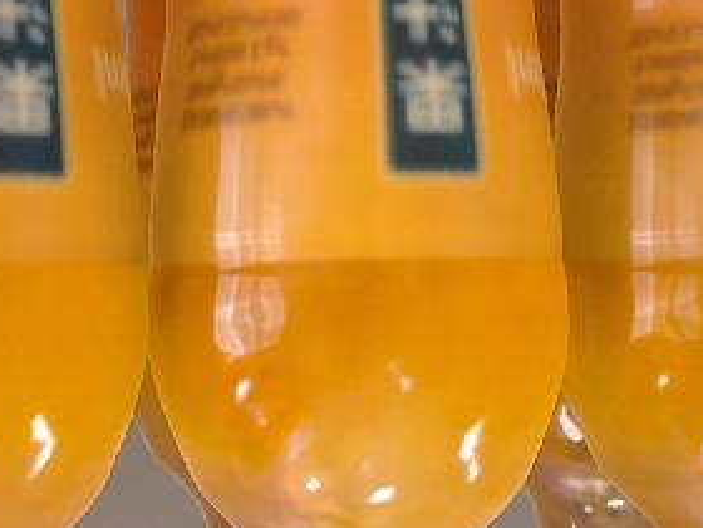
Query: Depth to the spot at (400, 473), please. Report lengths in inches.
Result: 9.5 in
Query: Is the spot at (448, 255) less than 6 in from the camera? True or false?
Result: false
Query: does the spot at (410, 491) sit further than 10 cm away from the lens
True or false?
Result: true
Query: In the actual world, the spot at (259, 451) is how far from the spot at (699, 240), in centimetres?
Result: 7.3 cm
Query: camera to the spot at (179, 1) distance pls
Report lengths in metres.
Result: 0.256 m
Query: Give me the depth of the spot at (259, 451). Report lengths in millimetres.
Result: 243 mm
